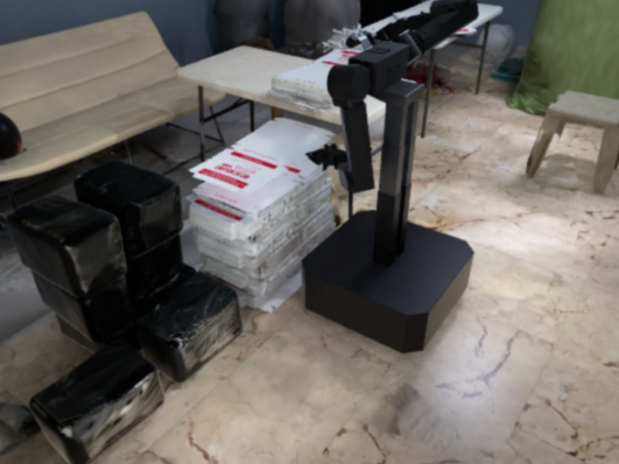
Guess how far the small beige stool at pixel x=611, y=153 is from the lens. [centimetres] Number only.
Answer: 328
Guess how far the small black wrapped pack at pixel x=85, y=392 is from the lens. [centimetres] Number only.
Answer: 188
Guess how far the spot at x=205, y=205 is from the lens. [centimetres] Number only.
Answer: 237
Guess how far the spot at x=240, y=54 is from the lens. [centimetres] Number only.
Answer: 331
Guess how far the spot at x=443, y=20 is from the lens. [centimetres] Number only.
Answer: 221
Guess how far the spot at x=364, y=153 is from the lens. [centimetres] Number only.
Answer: 201
